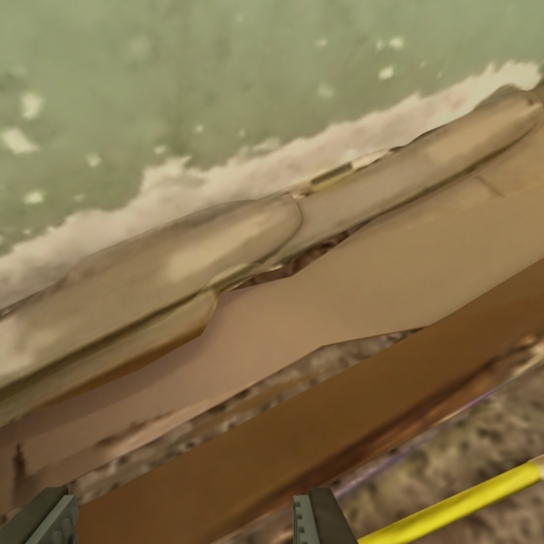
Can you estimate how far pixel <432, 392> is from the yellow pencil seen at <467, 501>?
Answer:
3.3cm
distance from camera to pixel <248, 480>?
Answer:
14.2cm
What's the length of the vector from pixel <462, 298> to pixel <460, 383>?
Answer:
3.4cm
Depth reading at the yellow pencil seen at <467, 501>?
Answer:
12.9cm
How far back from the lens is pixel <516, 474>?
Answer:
13.2cm
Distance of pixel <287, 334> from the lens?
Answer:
17.2cm
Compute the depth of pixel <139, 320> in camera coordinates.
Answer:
16.4cm
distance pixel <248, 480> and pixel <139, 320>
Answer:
6.7cm
